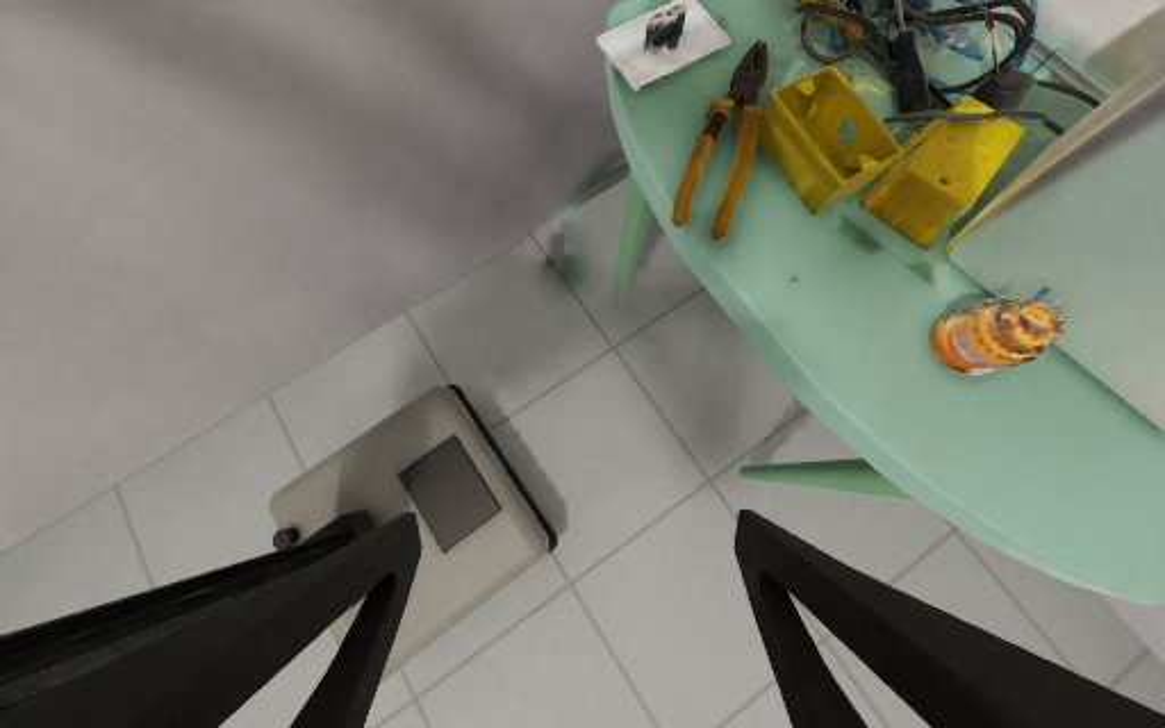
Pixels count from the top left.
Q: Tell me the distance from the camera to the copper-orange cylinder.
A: 11.0 inches.
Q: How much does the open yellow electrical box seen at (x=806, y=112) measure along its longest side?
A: 4.5 inches.
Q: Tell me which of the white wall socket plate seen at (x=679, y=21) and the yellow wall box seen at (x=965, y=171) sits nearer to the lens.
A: The yellow wall box.
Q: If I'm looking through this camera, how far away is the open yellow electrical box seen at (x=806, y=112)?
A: 14.8 inches.
